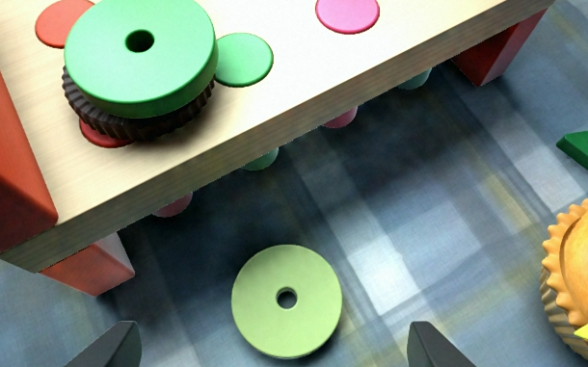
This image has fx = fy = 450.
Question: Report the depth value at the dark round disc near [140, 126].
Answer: Around 5.0 inches.

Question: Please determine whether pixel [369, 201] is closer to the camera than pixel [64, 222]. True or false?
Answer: false

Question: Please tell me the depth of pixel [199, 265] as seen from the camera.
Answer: Maybe 7.3 inches.

